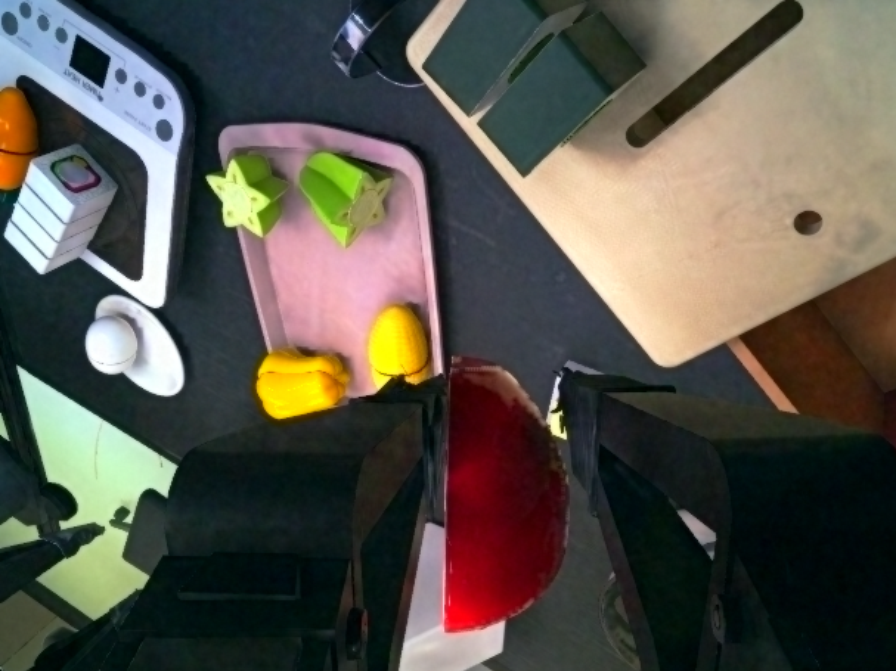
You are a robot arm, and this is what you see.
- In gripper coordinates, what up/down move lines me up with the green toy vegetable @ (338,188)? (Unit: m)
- It's 0.016 m down in the gripper's frame.
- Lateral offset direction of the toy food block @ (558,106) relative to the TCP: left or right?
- My answer: right.
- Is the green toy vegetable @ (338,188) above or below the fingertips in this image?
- The green toy vegetable @ (338,188) appears above the fingertips in the image.
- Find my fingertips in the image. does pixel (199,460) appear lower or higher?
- In the image, pixel (199,460) appears lower than the fingertips.
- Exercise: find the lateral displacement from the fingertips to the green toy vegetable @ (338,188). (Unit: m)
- It's 0.080 m left.
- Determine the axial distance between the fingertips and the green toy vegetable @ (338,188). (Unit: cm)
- 26.2 cm along the approach axis.
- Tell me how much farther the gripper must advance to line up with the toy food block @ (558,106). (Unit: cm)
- Approx. 7.0 cm.
